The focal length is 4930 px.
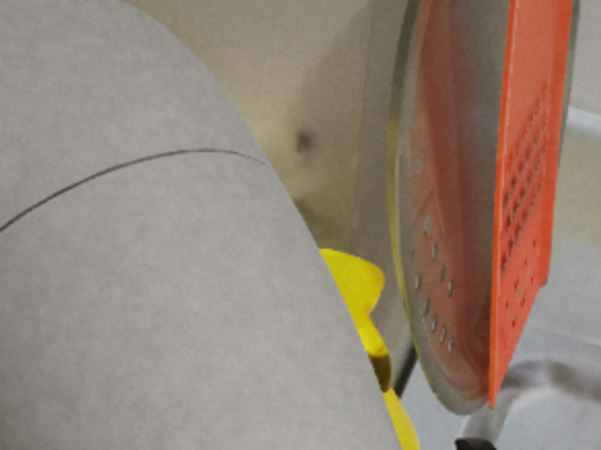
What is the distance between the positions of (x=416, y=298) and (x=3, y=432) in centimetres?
69.2

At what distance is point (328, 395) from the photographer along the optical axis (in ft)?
3.95

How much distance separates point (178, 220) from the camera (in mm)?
1213

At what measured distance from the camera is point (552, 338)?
7.340 ft

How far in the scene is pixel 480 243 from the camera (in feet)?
6.63

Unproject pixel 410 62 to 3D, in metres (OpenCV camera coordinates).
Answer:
(0.041, -0.061, 1.853)

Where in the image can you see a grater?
[513,278]

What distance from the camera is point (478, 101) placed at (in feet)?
6.49

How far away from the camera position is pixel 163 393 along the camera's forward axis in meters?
1.19

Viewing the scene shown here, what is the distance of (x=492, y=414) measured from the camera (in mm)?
2211

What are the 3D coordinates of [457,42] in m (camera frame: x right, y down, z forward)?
(0.062, -0.072, 1.936)

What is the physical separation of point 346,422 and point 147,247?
0.213ft

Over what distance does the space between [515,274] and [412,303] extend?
132 mm

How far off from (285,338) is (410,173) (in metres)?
0.70

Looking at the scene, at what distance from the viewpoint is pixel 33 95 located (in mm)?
1230
